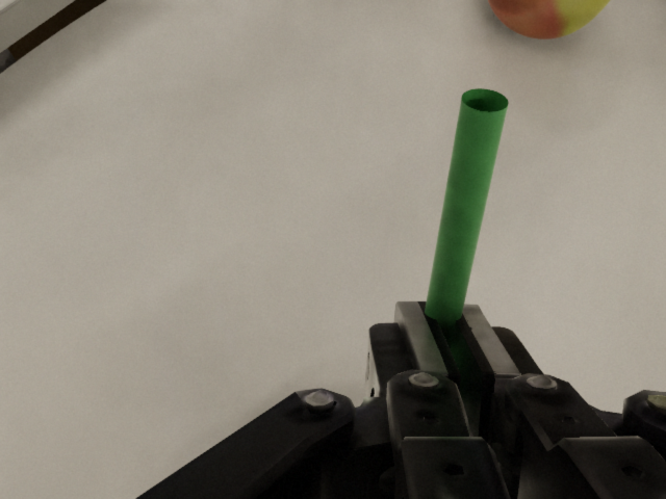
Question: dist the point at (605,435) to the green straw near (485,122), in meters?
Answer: 0.053

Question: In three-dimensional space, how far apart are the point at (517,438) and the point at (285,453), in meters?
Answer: 0.042

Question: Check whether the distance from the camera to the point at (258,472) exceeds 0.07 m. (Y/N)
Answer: Y

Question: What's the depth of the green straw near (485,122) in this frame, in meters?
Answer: 0.123

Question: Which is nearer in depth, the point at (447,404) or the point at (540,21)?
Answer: point at (447,404)

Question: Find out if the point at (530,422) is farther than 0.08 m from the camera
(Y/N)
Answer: Y

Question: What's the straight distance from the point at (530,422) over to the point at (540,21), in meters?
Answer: 0.292

